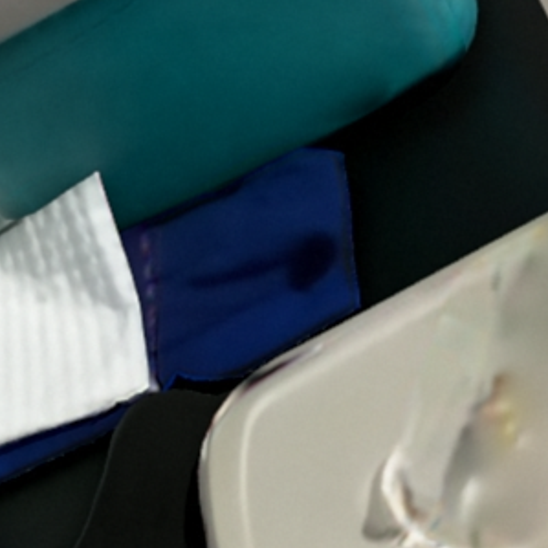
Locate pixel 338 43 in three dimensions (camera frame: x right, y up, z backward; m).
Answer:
(0.025, 0.090, -0.546)

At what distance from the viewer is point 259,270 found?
22.04 inches

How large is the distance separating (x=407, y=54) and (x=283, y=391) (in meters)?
0.165

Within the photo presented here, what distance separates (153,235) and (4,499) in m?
0.132

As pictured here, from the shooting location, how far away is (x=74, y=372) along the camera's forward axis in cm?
57.0

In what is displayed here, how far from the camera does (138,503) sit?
1.686 feet

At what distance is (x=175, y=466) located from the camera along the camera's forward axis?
0.508 metres

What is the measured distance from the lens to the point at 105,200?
0.578 metres

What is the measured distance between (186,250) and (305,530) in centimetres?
18.8

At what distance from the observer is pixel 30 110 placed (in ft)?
1.786

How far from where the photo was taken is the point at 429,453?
422 mm

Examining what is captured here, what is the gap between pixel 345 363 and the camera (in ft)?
1.509

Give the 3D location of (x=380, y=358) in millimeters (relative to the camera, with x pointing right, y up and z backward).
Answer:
(35, -28, -453)

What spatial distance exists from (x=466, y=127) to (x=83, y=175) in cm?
16.0

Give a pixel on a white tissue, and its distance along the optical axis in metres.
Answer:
(2, 358), 0.587 metres
